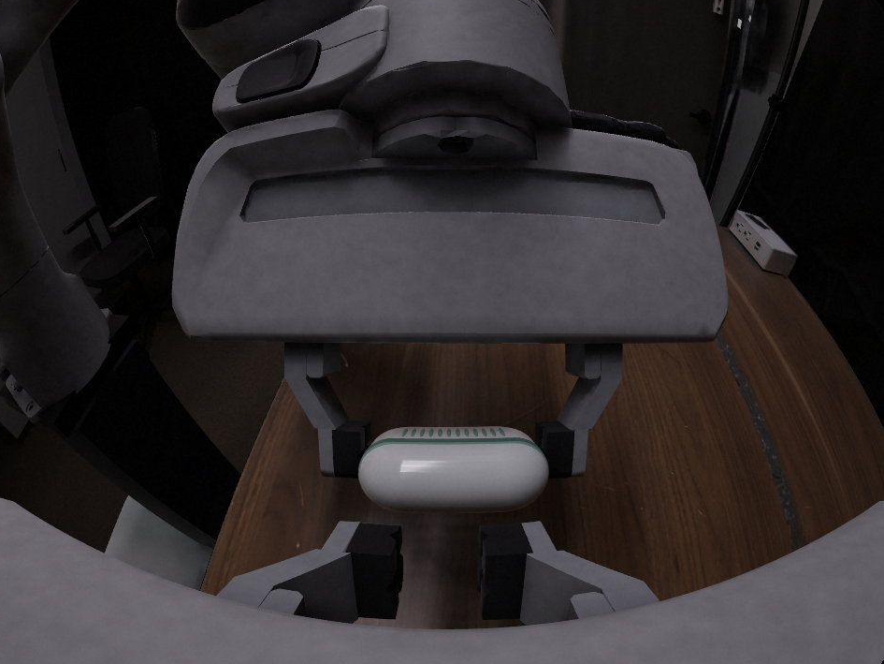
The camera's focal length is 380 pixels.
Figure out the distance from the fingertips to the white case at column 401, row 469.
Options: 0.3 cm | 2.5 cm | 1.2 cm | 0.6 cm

2.5 cm

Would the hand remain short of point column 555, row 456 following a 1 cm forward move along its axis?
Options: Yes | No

Yes

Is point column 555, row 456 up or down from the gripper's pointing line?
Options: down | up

up

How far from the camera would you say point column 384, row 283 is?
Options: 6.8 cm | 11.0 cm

11.0 cm

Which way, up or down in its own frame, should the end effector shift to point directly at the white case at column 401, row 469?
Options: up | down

up

